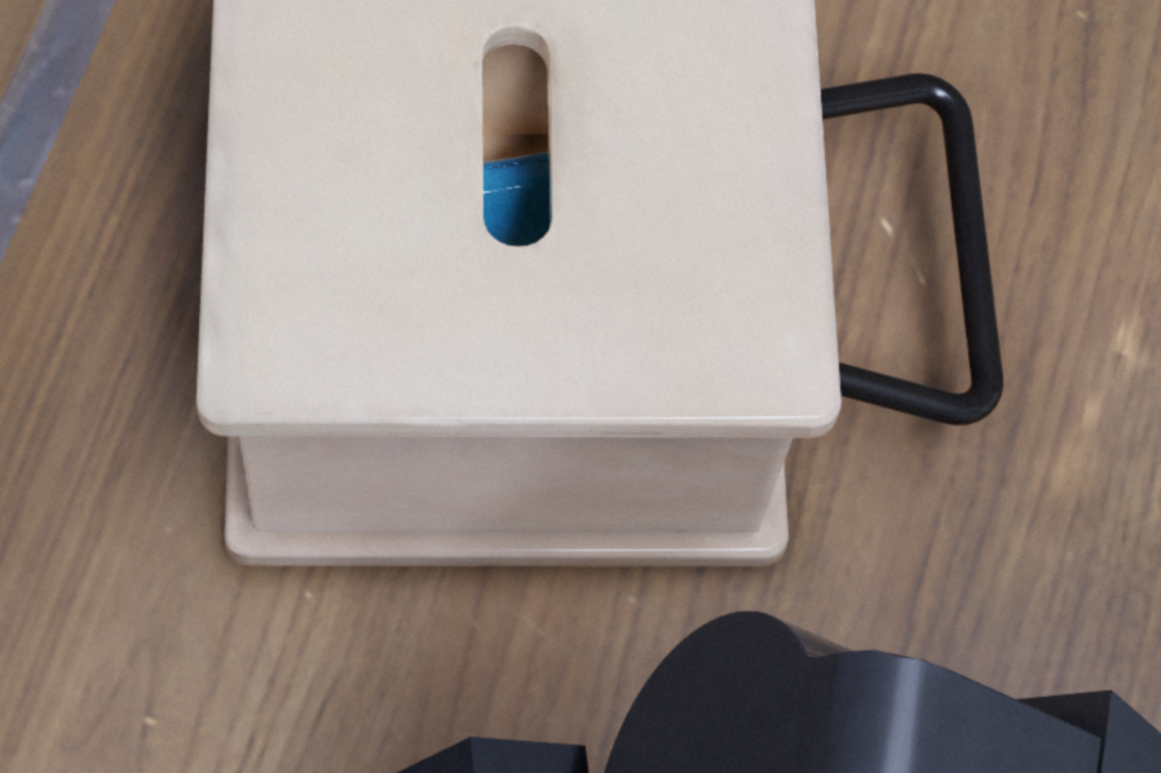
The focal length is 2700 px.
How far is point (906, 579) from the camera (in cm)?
72.5
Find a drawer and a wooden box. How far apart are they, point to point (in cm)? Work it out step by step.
Drawer: pixel (948, 101), depth ≈ 73.2 cm
Wooden box: pixel (696, 241), depth ≈ 64.3 cm
Difference in the image plane ≈ 8.4 cm
Depth difference = 73.2 - 64.3 = 8.9 cm
Straight-line distance = √(difference in the image plane² + depth difference²) = √(8.4² + 8.9²) = 12.2 cm
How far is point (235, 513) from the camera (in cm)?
71.7
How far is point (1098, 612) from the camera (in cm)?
72.2
